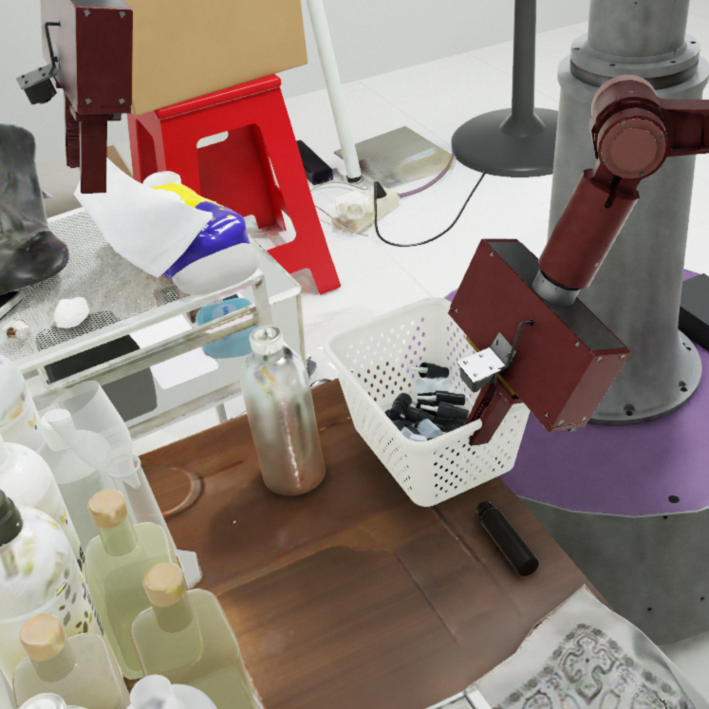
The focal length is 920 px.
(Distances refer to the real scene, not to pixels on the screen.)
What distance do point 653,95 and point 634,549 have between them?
0.572 metres

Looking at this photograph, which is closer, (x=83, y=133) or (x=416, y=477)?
(x=83, y=133)

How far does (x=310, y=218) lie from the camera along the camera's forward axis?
1.916 m

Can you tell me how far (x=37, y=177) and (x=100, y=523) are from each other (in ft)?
1.753

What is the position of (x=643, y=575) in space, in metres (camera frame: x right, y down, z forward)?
(0.348, 0.266, 1.111)

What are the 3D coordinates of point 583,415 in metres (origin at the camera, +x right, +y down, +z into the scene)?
(0.190, 0.050, 0.767)

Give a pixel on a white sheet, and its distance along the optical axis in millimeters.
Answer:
(145,228), 983 millimeters

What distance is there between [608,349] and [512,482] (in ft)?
1.350

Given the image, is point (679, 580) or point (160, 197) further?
point (679, 580)

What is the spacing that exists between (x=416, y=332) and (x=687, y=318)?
48.1 cm

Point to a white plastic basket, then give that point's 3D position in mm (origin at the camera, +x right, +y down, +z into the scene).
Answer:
(369,409), at (15, 54, 906)

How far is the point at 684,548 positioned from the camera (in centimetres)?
108.4

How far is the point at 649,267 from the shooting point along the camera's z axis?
1.078m

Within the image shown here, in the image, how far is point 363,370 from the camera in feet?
3.282

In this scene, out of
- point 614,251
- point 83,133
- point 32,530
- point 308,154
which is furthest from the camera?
point 308,154

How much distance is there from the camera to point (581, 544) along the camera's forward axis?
3.583 feet

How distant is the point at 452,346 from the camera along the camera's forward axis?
3.310ft

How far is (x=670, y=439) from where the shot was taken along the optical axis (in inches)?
44.92

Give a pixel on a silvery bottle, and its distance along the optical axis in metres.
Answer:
(284, 413), 0.913 metres

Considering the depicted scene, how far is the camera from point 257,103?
1761 millimetres
